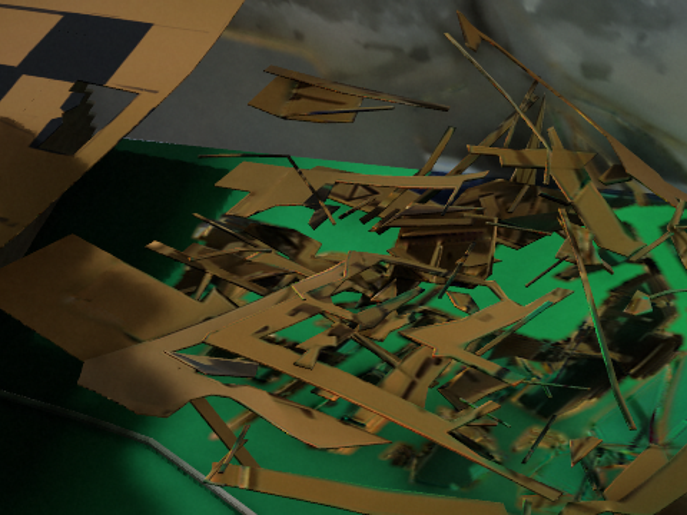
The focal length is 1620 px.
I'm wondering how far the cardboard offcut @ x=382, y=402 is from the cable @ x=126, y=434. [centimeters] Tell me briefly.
Estimated: 20.7 cm.
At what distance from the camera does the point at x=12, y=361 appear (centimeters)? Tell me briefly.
I'd estimate 120.8 cm.
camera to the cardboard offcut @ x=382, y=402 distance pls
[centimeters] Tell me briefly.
103.1 cm.
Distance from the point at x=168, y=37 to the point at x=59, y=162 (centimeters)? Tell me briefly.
Roughly 17.5 cm in a straight line.
